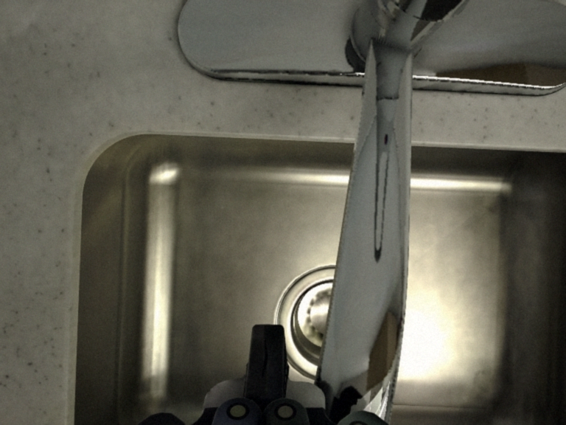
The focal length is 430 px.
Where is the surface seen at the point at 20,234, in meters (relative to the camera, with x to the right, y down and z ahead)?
(-0.169, 0.014, 0.275)

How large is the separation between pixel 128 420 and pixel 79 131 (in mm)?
276

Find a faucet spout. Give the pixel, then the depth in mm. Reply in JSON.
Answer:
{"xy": [386, 158], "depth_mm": 175}

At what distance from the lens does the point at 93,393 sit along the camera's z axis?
33.2 cm

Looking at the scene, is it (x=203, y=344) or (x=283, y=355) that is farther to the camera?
(x=203, y=344)

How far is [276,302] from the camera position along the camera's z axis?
429 mm

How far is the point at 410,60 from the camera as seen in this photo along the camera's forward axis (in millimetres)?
219

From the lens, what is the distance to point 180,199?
1.395 feet

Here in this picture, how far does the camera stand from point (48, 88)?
274 mm

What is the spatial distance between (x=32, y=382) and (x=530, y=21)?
1.270 feet

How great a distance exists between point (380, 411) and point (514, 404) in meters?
0.374

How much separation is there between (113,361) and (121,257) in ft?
0.299

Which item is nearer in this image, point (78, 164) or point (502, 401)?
point (78, 164)

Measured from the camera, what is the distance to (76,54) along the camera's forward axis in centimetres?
27.4

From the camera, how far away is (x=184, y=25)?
0.867 feet

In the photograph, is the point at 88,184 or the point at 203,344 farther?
the point at 203,344

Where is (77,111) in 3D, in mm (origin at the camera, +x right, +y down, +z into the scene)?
(-132, -65, 274)

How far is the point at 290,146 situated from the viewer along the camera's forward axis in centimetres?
39.5
